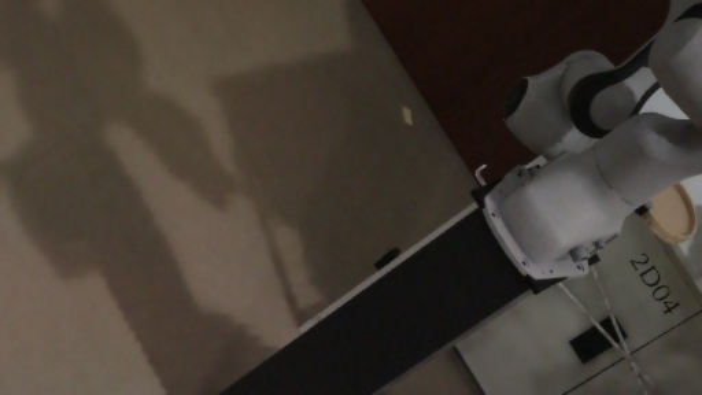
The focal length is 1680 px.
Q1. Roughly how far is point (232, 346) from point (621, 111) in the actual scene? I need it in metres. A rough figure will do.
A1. 0.9

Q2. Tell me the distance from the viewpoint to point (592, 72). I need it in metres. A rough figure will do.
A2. 2.5

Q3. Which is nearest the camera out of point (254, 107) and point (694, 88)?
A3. point (694, 88)

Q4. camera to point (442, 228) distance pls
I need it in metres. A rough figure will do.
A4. 3.0

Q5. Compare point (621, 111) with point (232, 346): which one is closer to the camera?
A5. point (621, 111)

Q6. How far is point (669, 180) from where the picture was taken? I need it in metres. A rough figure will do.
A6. 2.3

